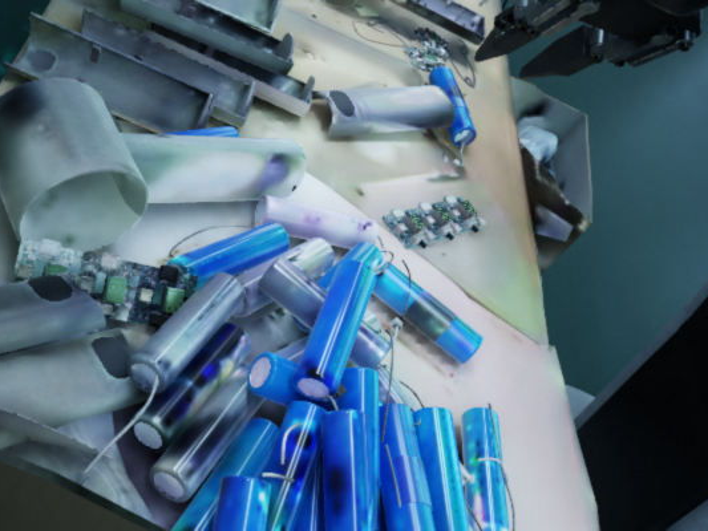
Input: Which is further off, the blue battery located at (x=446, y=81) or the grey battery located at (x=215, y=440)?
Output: Of the pair the blue battery located at (x=446, y=81) and the grey battery located at (x=215, y=440), the one farther out is the blue battery.
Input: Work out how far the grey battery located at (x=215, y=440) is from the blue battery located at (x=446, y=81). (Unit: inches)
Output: The distance from the grey battery located at (x=215, y=440) to the blue battery located at (x=446, y=81) is 13.7 in.
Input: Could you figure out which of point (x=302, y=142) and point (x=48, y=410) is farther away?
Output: Looking at point (x=302, y=142) and point (x=48, y=410), the one further back is point (x=302, y=142).
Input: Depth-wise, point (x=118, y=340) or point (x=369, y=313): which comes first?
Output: Between point (x=369, y=313) and point (x=118, y=340), the nearer to the camera turns out to be point (x=118, y=340).
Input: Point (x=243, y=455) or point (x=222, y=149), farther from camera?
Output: Between point (x=243, y=455) and point (x=222, y=149), the more distant from the lens is point (x=222, y=149).
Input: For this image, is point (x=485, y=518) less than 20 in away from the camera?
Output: Yes
